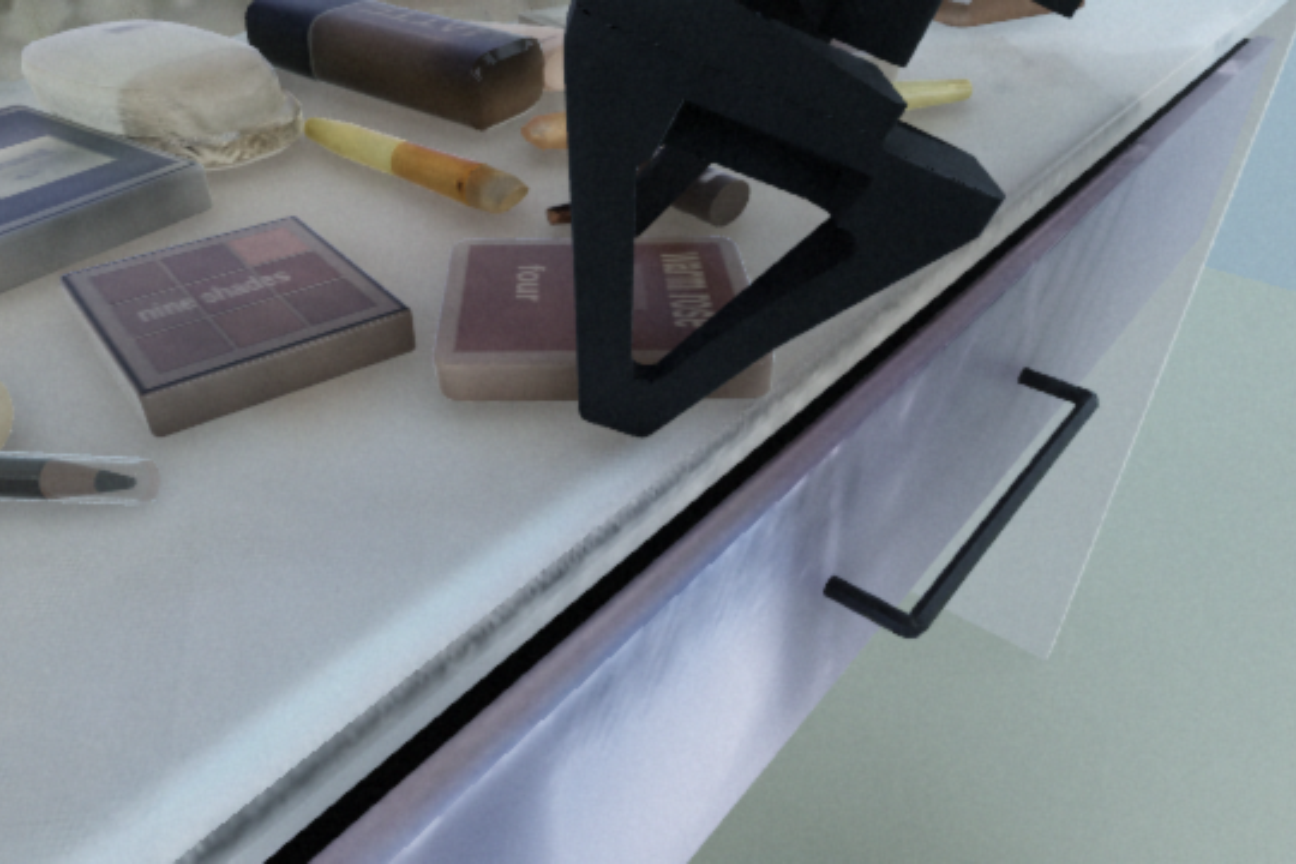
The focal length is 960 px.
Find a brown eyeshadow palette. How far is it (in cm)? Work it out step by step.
Pixel: (190, 320)
Edges: (100, 359), (366, 271)
Size in pixels = sqrt((366 - 100)**2 + (359 - 271)**2) = 280 px
Actual size ~ 5.8 cm
Depth = focal length * actual size / size in pixels = 960 * 5.8 / 280 = 19.9 cm
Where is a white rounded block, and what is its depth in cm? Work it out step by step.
Pixel: (87, 70)
Edges: (40, 38), (302, 134)
Size in pixels = sqrt((302 - 40)**2 + (134 - 38)**2) = 279 px
Actual size ~ 8.9 cm
Depth = focal length * actual size / size in pixels = 960 * 8.9 / 279 = 30.6 cm
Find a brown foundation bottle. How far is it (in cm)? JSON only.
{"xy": [498, 66], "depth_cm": 31.3}
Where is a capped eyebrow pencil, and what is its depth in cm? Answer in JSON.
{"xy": [20, 469], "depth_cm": 16.9}
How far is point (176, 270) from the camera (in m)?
0.224
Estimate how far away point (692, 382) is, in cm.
17.5
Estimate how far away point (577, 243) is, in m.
0.153
